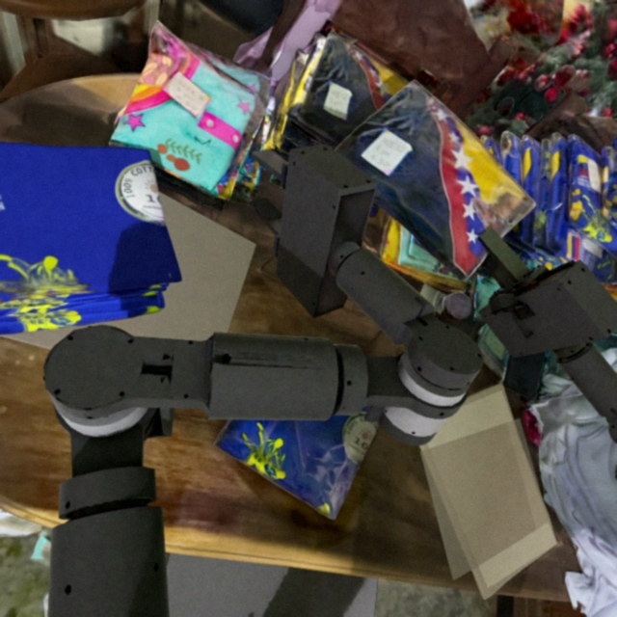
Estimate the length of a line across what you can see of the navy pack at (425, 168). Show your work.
Physical size ≈ 21.3 cm
Endpoints: (370, 116), (488, 229)
Size in the image = sqrt((488 - 370)^2 + (229 - 116)^2) = 163 px
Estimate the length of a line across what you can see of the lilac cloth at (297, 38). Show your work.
Physical size ≈ 13.9 cm
Endpoints: (269, 75), (317, 12)
Size in the image = sqrt((317 - 269)^2 + (75 - 12)^2) = 79 px
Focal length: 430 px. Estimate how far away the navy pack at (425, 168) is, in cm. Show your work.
Distance from the camera = focal length * physical size / size in the image = 430 * 21.3 / 163 = 56.2 cm
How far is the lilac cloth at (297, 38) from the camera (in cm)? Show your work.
Distance from the camera = focal length * physical size / size in the image = 430 * 13.9 / 79 = 75.7 cm
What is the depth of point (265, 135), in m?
0.704
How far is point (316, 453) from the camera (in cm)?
64.7
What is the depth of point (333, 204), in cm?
38.0
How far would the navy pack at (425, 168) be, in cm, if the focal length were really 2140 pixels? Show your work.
Distance from the camera = focal length * physical size / size in the image = 2140 * 21.3 / 163 = 279.6 cm
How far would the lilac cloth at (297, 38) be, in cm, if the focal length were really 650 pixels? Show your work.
Distance from the camera = focal length * physical size / size in the image = 650 * 13.9 / 79 = 114.4 cm
